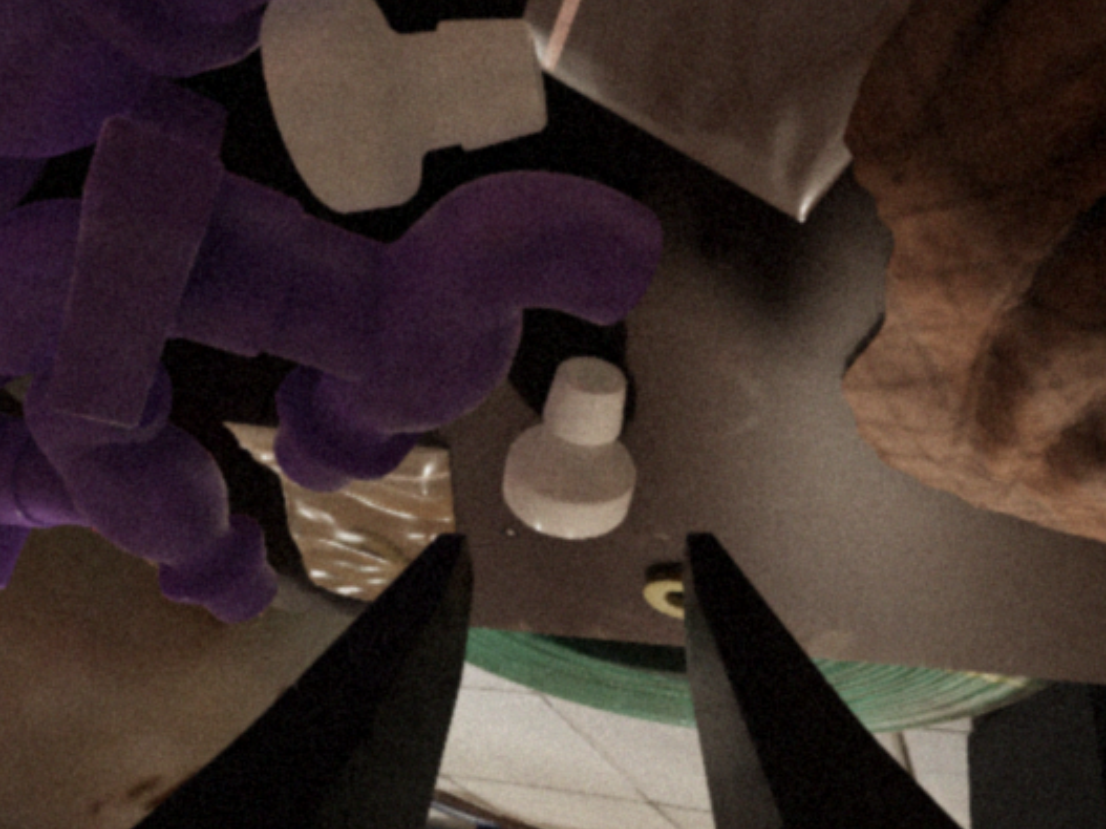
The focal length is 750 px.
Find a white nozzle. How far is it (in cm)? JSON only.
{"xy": [351, 66], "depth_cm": 8.1}
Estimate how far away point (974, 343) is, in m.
0.107
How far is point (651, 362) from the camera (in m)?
0.133
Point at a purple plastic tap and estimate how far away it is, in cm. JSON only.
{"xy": [164, 490], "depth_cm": 15.8}
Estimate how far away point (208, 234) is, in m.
0.092
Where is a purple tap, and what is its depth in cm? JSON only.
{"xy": [221, 284], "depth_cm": 9.4}
